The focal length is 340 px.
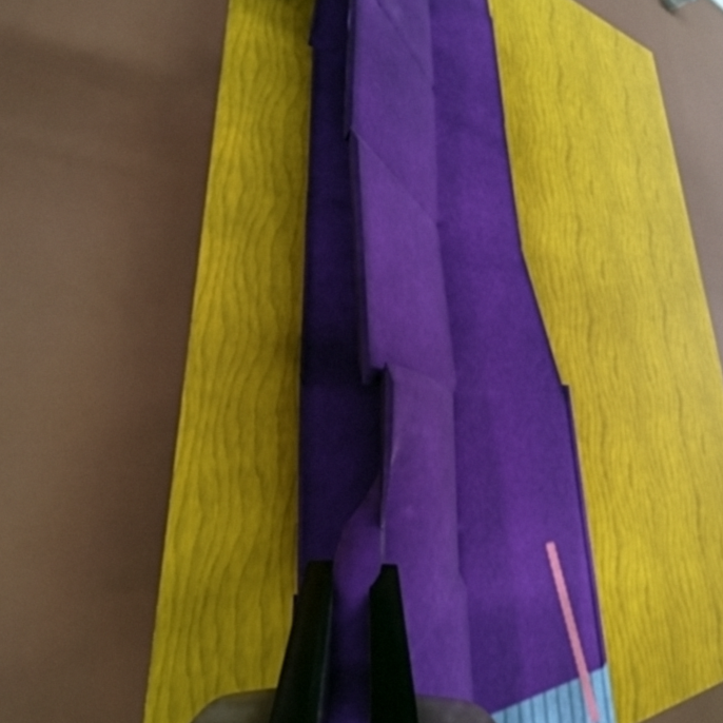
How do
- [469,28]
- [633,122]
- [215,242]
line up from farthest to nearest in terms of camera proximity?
[633,122]
[469,28]
[215,242]

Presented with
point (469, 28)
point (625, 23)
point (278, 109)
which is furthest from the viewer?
point (625, 23)

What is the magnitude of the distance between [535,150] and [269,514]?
263 millimetres

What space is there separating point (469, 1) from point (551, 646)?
0.354 metres

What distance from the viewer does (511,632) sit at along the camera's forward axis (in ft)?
0.458

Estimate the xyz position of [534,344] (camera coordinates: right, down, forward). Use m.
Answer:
(0.090, -0.009, 0.174)

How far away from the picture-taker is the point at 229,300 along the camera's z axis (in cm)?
13.2

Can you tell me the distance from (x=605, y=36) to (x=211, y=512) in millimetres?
455

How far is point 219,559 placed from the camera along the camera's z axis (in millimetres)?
116

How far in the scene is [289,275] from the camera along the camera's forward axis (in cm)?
14.3

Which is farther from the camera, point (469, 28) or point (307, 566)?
point (469, 28)

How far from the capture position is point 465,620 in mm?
131

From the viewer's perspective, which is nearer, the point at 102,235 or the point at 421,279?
the point at 421,279

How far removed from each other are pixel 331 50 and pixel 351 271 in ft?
0.388

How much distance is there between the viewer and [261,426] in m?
0.128

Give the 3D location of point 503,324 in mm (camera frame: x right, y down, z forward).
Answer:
(72, -19, 169)

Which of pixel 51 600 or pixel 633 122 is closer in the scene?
pixel 51 600

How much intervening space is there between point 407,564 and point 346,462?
0.041 meters

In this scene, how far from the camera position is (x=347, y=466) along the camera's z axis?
0.433ft

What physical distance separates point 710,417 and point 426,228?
254 millimetres

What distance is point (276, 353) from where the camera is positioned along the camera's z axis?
135 mm

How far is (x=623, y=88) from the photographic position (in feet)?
0.912

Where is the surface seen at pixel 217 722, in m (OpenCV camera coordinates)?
(-0.021, 0.052, 0.050)
